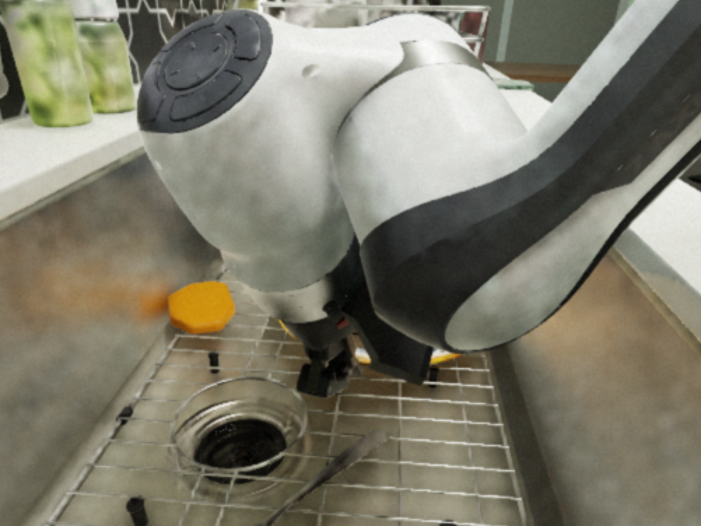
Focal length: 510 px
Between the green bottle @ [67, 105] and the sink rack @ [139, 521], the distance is 0.403 m.
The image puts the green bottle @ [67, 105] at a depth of 0.527 m.
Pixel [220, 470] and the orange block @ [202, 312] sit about 0.227 m from each other.
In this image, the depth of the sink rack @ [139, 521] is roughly 0.391 m.
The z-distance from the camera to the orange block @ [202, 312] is 0.600 m.
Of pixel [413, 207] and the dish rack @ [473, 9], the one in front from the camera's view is pixel [413, 207].
